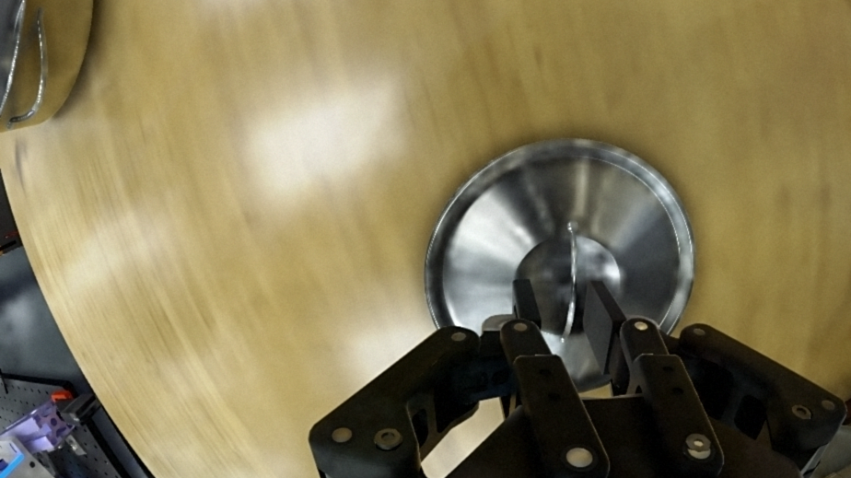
[request] Distance the end effector must still advance to draw even with the surface at (332,371)? Answer in a sentence.
[reply] The surface at (332,371) is 13 millimeters ahead.
[request] Which vertical adjustment, up or down in the camera picture, aims the jaws straight at the surface at (806,340)? Tell me briefly.
[reply] Down, as the camera sees it.
[request] how far forward must the claw go to be level with the surface at (806,340)
Tell me briefly.
[reply] Roughly 13 millimeters ahead of the tips.
[request] Which ways, and how much each, should the gripper shift so its fingertips land on the surface at (138,132)? Reply in plain English.
[reply] To get to the surface at (138,132): 205 millimeters to the left, 79 millimeters up and 13 millimeters forward.
[request] The surface at (806,340), left of the hand or right of it? Tell me briefly.
[reply] Looks like right.
[request] Estimate how far the surface at (332,371) sits to the left or right of the gripper tips. Tell me briefly.
[reply] Probably 107 millimeters to the left.
